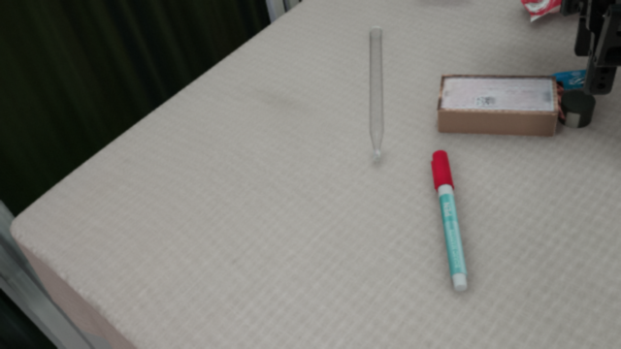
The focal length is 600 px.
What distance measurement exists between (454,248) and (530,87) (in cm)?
19.9

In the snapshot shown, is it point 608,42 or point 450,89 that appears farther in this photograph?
point 450,89

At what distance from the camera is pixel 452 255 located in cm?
47.4

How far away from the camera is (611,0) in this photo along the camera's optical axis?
453mm

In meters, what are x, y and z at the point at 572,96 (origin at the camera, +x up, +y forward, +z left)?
(0.074, 0.568, -0.250)

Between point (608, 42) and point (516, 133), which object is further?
point (516, 133)

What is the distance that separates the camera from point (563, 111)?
56.6cm

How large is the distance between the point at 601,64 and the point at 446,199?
161 mm

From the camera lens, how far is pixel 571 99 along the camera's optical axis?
0.57 metres

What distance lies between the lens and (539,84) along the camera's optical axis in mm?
577

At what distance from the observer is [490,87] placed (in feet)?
1.92

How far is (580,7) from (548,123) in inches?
4.18

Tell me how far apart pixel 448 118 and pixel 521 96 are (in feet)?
0.23

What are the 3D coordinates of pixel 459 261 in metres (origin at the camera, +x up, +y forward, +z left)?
(-0.068, 0.468, -0.117)

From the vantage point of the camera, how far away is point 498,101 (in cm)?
56.9

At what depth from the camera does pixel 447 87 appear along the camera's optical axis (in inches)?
23.42
